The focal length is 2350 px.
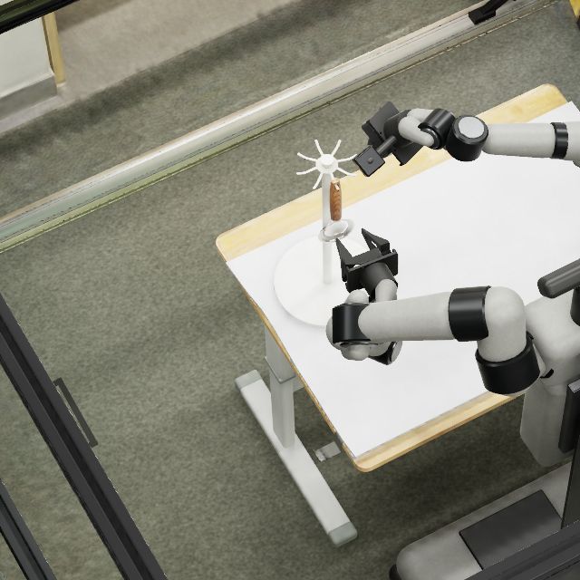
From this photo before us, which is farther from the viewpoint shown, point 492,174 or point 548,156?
point 492,174

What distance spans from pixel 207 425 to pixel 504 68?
118.8 centimetres

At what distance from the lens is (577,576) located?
434.6 cm

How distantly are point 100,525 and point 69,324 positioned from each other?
2.531m

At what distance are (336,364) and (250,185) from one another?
104.4 centimetres

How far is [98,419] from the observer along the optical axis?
5167 mm

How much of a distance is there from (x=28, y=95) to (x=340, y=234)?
4.615 ft

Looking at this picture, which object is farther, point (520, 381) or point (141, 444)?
point (141, 444)

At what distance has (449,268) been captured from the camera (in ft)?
15.227

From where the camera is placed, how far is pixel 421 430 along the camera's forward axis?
4.475 meters

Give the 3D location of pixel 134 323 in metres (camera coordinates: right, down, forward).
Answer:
(-0.350, 0.076, 5.293)

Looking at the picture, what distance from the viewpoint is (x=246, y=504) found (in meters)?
5.049

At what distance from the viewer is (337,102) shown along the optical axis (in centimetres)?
560.4

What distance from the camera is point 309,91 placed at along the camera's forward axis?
559.7 cm

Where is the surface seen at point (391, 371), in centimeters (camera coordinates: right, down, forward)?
(19.6, 15.6, 452.2)

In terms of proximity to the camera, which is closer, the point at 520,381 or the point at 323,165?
the point at 520,381

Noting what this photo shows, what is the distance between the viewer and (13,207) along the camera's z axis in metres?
5.467

